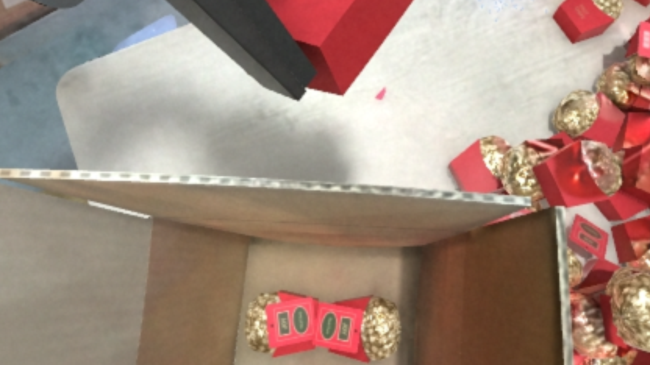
The distance between the lens and the spot at pixel <102, 283> is 24.7cm.
The distance between the lens and the spot at pixel <407, 331> is 43.0cm.
Seen from the camera, of the spot at pixel <383, 11> and the spot at pixel <264, 255> the further one is the spot at pixel <264, 255>.
Seen from the camera, the spot at pixel <472, 322> lies at a depth of 21.9cm.
